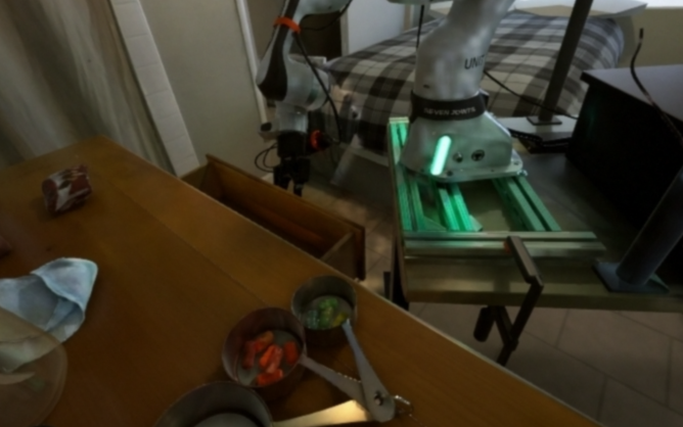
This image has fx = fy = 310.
does the metal measuring cup at (232,405) sit closer to the lens than the snack wrapper at (60,193) does
Answer:
Yes.
Which one is more in the foreground, the point at (527,279) or the point at (488,394)?
Answer:
the point at (488,394)
How far into the scene is the point at (78,338), counting from the camera?
Answer:
The camera is 31.4 cm from the point at (78,338).
Tell me how far into the scene the point at (320,255) sits, measured from the camera.
Answer:
Looks like 72.7 cm.
How much distance lies between the metal measuring cup at (232,405) and the snack wrapper at (60,193), point to point?
Answer:
About 46.9 cm apart.
